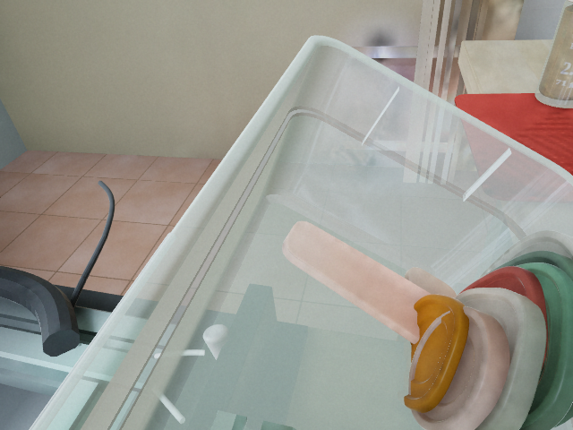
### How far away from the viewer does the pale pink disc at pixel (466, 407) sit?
7.4 inches.

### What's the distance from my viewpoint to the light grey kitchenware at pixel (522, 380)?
7.2 inches.

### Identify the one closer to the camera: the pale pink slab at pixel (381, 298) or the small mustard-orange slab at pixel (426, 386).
The small mustard-orange slab.

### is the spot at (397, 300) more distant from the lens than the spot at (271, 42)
No.

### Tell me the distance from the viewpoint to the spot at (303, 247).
10.5 inches.

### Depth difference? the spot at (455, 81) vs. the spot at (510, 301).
58.4 inches.

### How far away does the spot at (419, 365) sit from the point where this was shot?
9.5 inches.

